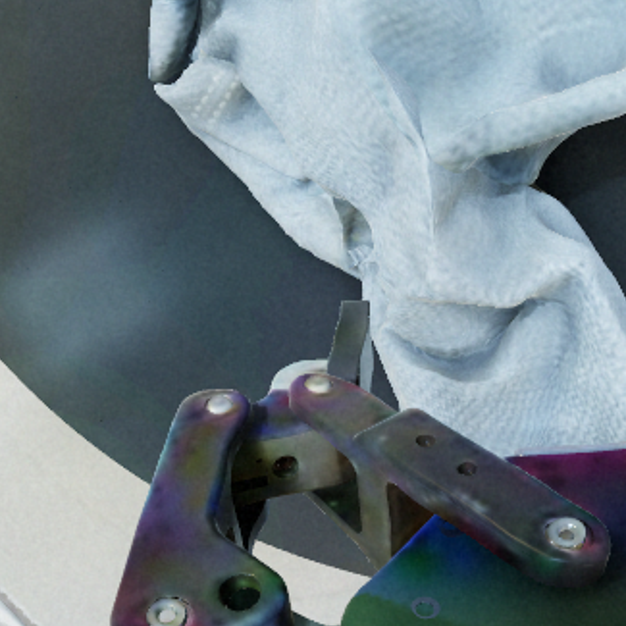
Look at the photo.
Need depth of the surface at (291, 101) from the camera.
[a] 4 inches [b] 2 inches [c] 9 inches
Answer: [c]
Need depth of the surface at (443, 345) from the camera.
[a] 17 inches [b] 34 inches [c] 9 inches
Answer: [c]
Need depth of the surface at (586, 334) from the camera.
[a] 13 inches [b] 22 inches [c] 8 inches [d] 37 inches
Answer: [c]
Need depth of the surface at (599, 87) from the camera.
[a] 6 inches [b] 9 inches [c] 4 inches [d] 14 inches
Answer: [a]
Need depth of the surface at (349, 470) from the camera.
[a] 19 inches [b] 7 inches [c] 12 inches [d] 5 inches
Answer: [d]
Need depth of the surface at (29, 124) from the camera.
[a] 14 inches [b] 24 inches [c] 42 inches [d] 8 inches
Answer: [a]
